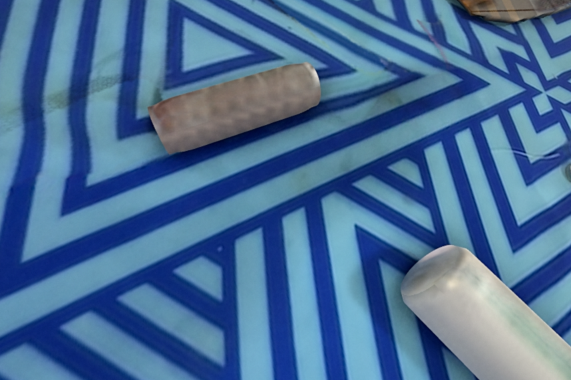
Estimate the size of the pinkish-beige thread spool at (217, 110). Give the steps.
Physical span ≈ 6.0 cm
Endpoints: (156, 131), (318, 77)
Span in the image = √((318 - 156)² + (131 - 77)²) = 171 px
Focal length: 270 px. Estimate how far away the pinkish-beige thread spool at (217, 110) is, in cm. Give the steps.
Distance from the camera = focal length × physical span / span in the image = 270 × 6.0 / 171 = 9.5 cm
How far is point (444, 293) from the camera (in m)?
0.073
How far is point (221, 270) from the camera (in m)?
0.091
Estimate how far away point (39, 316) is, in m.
0.080
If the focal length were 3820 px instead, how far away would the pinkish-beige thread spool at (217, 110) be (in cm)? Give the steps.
Distance from the camera = focal length × physical span / span in the image = 3820 × 6.0 / 171 = 134.0 cm
